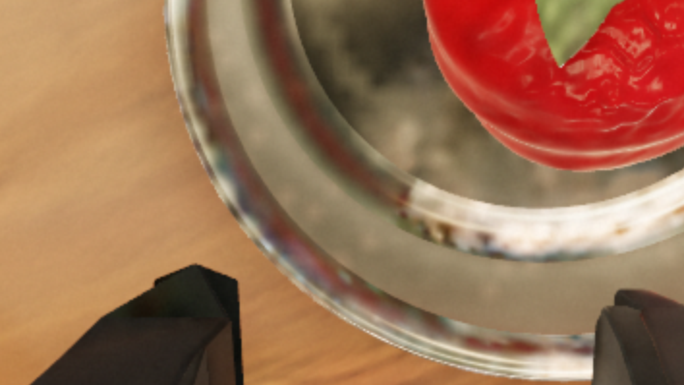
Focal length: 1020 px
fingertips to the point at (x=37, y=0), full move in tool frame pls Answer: left by 5.3cm, then up by 2.3cm, then forward by 5.5cm
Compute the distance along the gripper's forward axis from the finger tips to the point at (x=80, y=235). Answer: 5.6cm
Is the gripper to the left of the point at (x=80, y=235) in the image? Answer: no
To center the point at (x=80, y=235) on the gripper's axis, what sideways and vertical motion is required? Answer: left by 5.1cm, then down by 1.4cm
